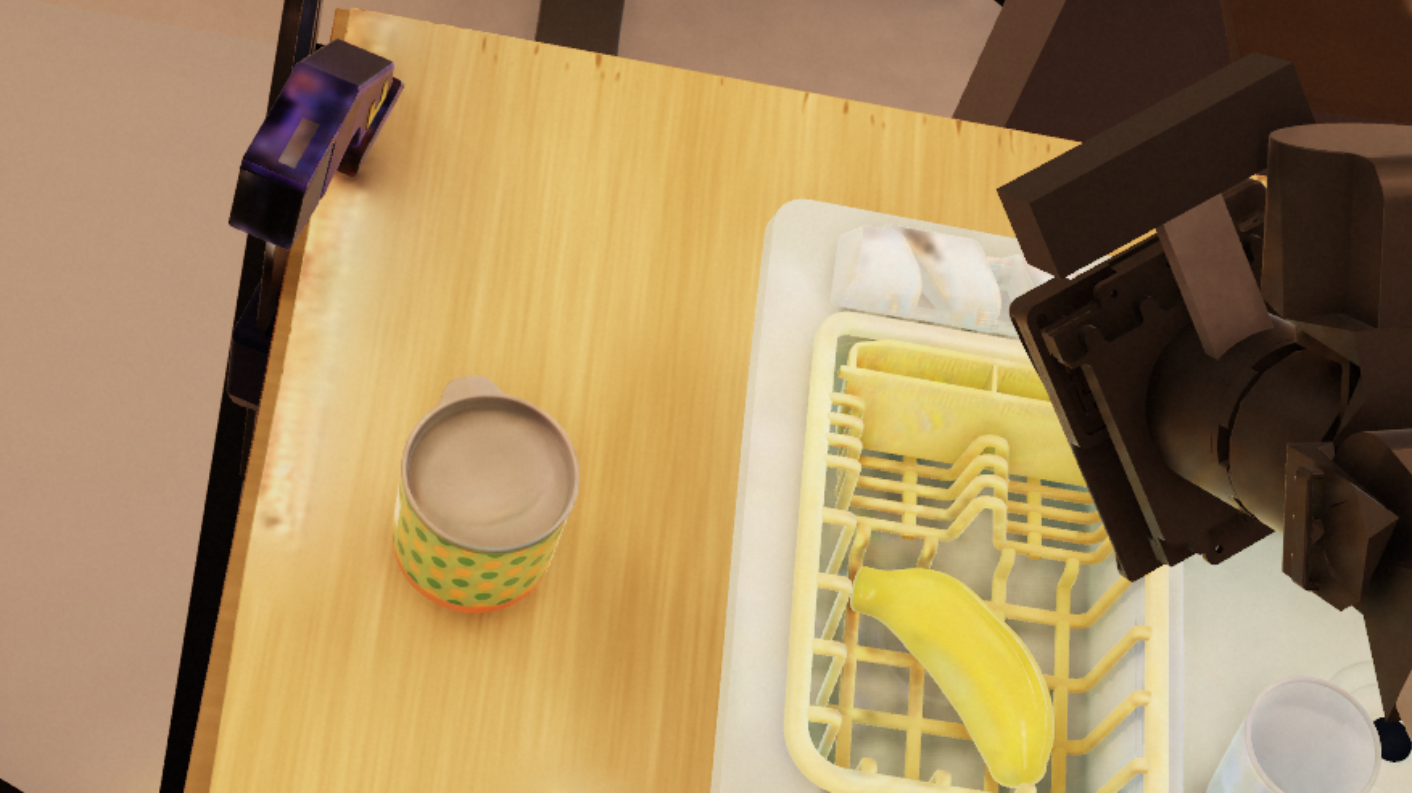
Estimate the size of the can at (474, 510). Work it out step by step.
Physical size ≈ 8.1 cm
Endpoints: (437, 602), (520, 398)
Apparent size = √((520 − 437)² + (602 − 398)²) = 220 px
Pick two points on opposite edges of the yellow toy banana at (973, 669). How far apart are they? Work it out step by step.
Physical size ≈ 8.7 cm
Endpoints: (892, 571), (1048, 759)
Apparent size = √((1048 − 892)² + (759 − 571)²) = 244 px
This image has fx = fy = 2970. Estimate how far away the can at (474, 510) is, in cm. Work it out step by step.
Depth = focal length × physical size / apparent size = 2970 × 8.1 / 220 = 109.3 cm
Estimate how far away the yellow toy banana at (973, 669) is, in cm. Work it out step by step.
Depth = focal length × physical size / apparent size = 2970 × 8.7 / 244 = 105.9 cm
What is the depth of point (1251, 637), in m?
1.127
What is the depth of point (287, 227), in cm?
110.5
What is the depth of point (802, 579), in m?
1.025
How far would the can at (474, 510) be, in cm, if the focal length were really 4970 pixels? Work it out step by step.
Depth = focal length × physical size / apparent size = 4970 × 8.1 / 220 = 183.0 cm
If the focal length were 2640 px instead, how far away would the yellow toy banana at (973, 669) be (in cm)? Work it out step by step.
Depth = focal length × physical size / apparent size = 2640 × 8.7 / 244 = 94.1 cm
